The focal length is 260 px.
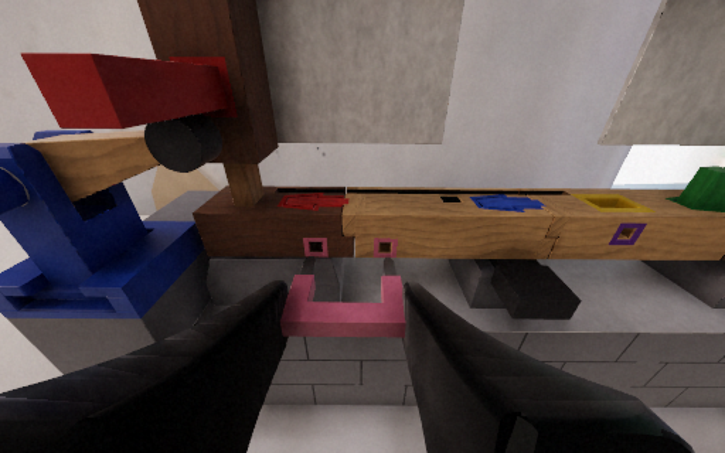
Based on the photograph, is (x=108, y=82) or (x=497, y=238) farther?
(x=497, y=238)

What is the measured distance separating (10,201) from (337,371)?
0.495ft

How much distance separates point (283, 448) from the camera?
0.15 meters

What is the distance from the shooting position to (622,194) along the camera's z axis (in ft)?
0.48

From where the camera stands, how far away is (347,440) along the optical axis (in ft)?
0.51

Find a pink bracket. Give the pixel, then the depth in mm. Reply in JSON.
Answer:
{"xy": [350, 322], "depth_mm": 87}

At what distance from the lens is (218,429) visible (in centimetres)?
5.3

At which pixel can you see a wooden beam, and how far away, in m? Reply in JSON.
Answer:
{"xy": [687, 230], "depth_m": 0.127}

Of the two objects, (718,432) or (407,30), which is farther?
(718,432)

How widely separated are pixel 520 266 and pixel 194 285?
167 millimetres

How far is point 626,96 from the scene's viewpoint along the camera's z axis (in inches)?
5.15

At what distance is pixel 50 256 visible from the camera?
0.10 m

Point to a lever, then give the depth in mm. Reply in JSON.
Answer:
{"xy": [82, 164], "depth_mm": 87}

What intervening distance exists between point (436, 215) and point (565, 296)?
6.4cm

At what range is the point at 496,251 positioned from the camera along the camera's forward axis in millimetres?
134

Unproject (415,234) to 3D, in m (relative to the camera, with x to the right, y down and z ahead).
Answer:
(0.027, 0.004, 0.129)

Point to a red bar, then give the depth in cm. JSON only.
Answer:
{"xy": [87, 75], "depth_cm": 5.2}

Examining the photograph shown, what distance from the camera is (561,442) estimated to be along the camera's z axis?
1.11 inches

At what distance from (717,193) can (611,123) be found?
0.192ft

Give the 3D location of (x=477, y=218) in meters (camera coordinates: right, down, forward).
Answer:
(0.056, -0.004, 0.124)

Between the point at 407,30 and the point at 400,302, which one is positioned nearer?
the point at 400,302
